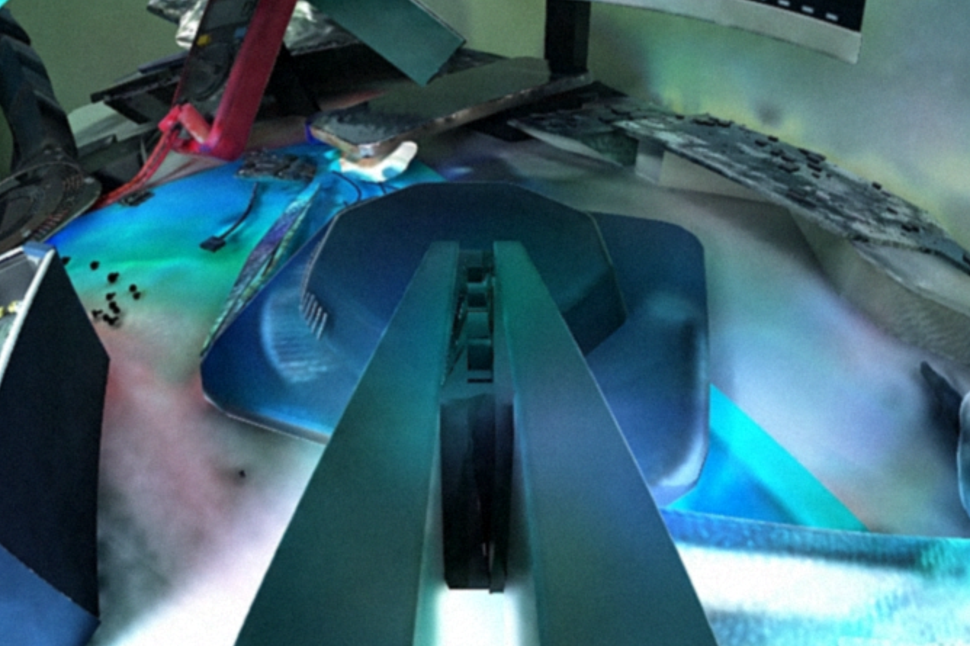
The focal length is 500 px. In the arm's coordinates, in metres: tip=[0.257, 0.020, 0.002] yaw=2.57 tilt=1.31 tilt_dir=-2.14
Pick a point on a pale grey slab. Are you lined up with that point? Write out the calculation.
Pale grey slab: at (946, 315)
Going straight down, the gripper lands at: (475, 467)
Error right in the picture ≈ 0.184 m
Error up in the picture ≈ 0.045 m
Picture right, in the arm's axes = (cos(yaw), sin(yaw)) = (cos(2.57), sin(2.57)) = (-0.841, 0.541)
Picture up, in the arm's axes = (-sin(yaw), cos(yaw)) = (-0.541, -0.841)
Move = error right × picture right + error up × picture up = 0.184 × (-0.841, 0.541) + 0.045 × (-0.541, -0.841) = (-0.179, 0.062) m
Goal = tip + move = (0.257, 0.020) + (-0.179, 0.062) = (0.078, 0.082) m
Length of the move = √((-0.179)² + 0.062²) = 0.189 m
Lined up (within 0.02 m)? 0.189 ≥ 0.02, so no
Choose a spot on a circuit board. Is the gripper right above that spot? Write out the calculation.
Circuit board: at (912, 228)
Going straight down, the gripper lands at: (475, 467)
Error right in the picture ≈ 0.211 m
Error up in the picture ≈ 0.102 m
Picture right, in the arm's axes = (cos(yaw), sin(yaw)) = (cos(2.57), sin(2.57)) = (-0.841, 0.541)
Picture up, in the arm's axes = (-sin(yaw), cos(yaw)) = (-0.541, -0.841)
Move = error right × picture right + error up × picture up = 0.211 × (-0.841, 0.541) + 0.102 × (-0.541, -0.841) = (-0.233, 0.028) m
Goal = tip + move = (0.257, 0.020) + (-0.233, 0.028) = (0.024, 0.048) m
Length of the move = √((-0.233)² + 0.028²) = 0.235 m
Lined up (within 0.02 m)? 0.235 ≥ 0.02, so no
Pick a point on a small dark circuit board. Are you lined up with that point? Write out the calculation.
Small dark circuit board: at (292, 169)
Going straight down, the gripper lands at: (475, 467)
Error right in the picture ≈ -0.097 m
Error up in the picture ≈ 0.181 m
Picture right, in the arm's axes = (cos(yaw), sin(yaw)) = (cos(2.57), sin(2.57)) = (-0.841, 0.541)
Picture up, in the arm's axes = (-sin(yaw), cos(yaw)) = (-0.541, -0.841)
Move = error right × picture right + error up × picture up = -0.097 × (-0.841, 0.541) + 0.181 × (-0.541, -0.841) = (-0.016, -0.205) m
Goal = tip + move = (0.257, 0.020) + (-0.016, -0.205) = (0.241, -0.185) m
Length of the move = √((-0.016)² + (-0.205)²) = 0.206 m
Lined up (within 0.02 m)? 0.206 ≥ 0.02, so no
